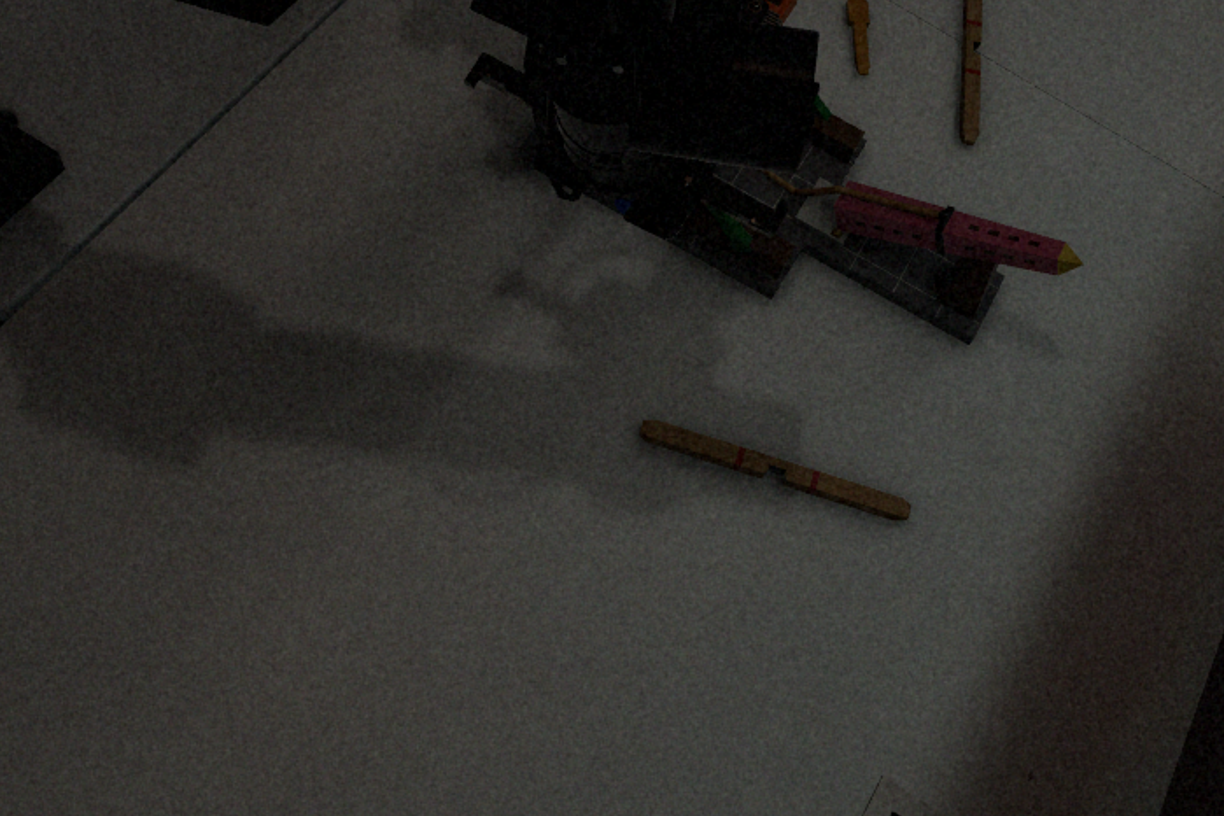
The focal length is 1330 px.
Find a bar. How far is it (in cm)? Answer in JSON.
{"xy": [885, 505], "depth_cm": 79.9}
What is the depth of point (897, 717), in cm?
75.1
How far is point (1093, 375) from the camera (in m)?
0.889
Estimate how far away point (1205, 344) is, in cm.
92.2
